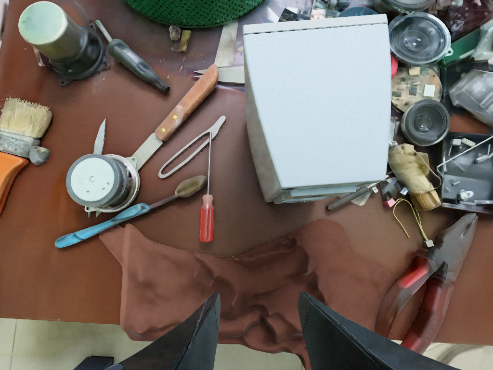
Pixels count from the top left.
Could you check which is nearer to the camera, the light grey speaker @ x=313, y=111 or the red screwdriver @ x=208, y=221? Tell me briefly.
The nearer one is the light grey speaker.
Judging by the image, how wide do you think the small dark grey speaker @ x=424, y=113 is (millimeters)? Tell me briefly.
I'd say 60 mm.
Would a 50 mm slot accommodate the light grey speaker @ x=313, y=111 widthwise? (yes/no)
No.
